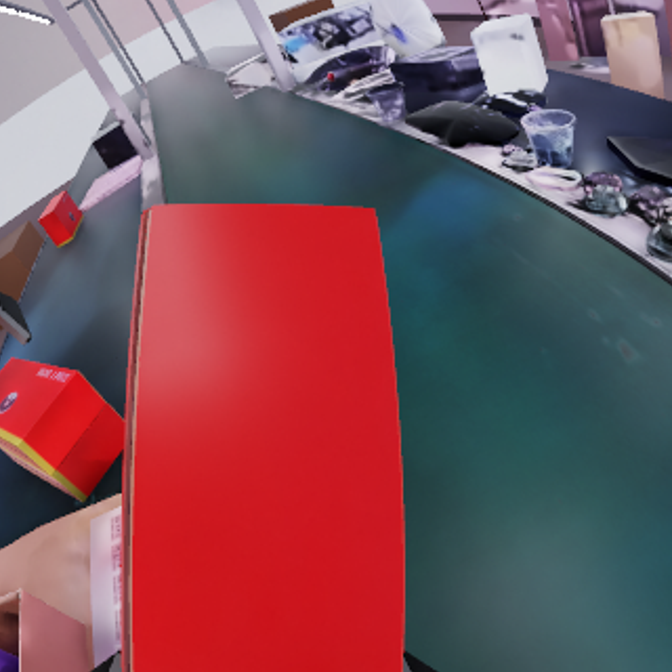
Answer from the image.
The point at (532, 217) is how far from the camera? 49.0 centimetres
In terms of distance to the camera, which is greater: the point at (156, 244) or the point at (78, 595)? the point at (78, 595)
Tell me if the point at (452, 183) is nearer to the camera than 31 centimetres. no
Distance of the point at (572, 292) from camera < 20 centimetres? no
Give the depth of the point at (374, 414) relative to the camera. 7.9 centimetres
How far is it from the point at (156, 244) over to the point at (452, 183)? 56.5 centimetres
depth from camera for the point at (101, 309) 65.4 centimetres
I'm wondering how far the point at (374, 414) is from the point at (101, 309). 66.9 centimetres
